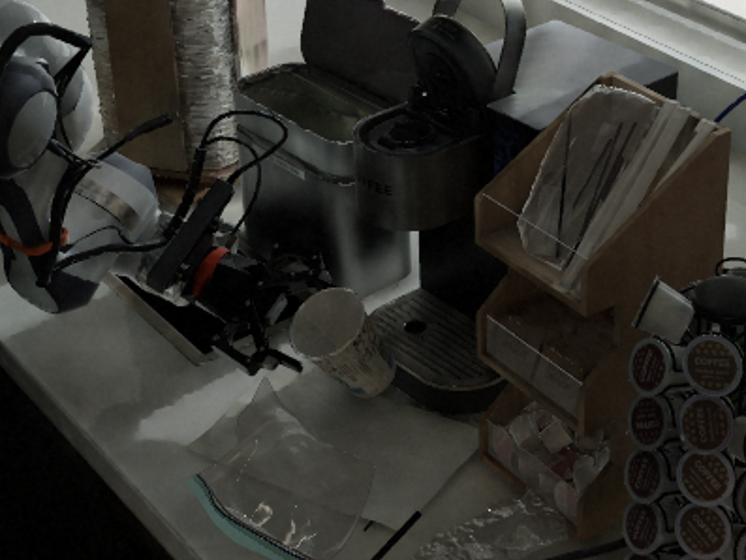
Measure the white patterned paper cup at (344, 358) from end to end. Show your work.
True span ≈ 13.2 cm
Opposite edges: (311, 295), (366, 398)
Span in pixels = √((366 − 311)² + (398 − 295)²) = 117 px
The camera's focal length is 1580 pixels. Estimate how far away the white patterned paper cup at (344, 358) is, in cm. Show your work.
Distance from the camera = focal length × true span ÷ span in pixels = 1580 × 13.2 ÷ 117 = 178.3 cm
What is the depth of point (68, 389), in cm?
178.2
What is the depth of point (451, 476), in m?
1.651
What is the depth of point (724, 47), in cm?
238.6
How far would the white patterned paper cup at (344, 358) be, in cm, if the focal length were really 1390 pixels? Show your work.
Distance from the camera = focal length × true span ÷ span in pixels = 1390 × 13.2 ÷ 117 = 156.8 cm
